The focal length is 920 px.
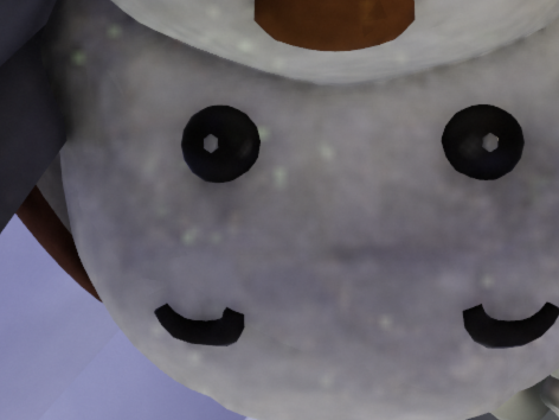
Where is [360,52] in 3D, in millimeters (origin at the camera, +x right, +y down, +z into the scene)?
(6, -12, 70)

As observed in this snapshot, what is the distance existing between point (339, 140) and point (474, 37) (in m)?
0.020

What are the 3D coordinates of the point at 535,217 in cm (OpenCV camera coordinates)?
(2.5, 0.1, 8.7)

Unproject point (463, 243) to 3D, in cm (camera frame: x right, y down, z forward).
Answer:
(1.7, 0.3, 8.7)

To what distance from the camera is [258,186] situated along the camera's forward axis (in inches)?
3.47

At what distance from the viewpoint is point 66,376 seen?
88.5 cm

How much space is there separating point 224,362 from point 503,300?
0.095 ft

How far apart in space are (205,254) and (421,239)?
2.1 cm

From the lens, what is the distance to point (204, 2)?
66 mm

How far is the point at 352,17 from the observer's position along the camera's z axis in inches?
2.40

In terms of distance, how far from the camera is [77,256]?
108 millimetres

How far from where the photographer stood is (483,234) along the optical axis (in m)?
0.087

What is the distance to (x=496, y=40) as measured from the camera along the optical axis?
0.235 ft

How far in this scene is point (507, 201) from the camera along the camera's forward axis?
87 mm

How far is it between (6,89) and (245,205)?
0.090 feet

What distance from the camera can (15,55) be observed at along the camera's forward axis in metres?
0.099
